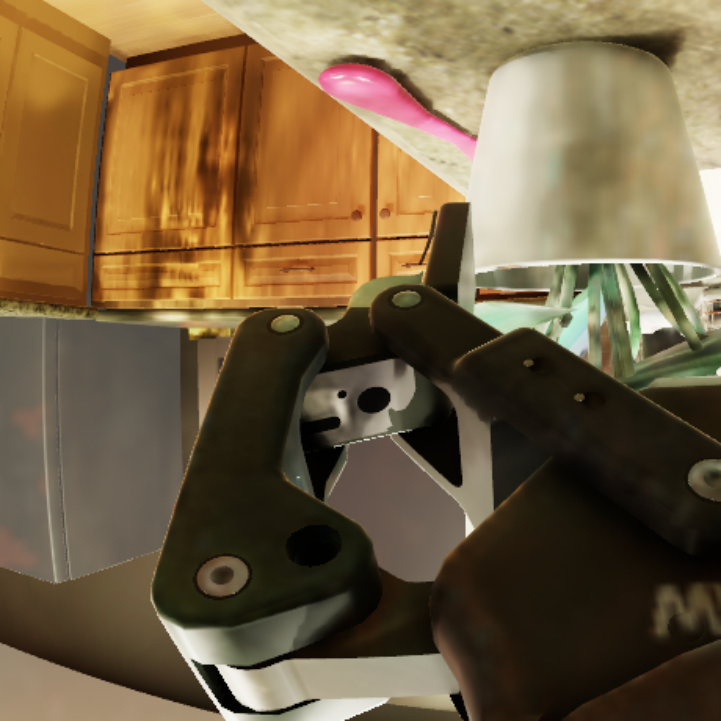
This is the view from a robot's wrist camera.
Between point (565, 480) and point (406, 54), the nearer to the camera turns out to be point (565, 480).
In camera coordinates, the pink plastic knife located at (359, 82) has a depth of 8 in.
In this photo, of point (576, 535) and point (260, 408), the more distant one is point (260, 408).
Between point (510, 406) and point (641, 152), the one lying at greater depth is point (641, 152).
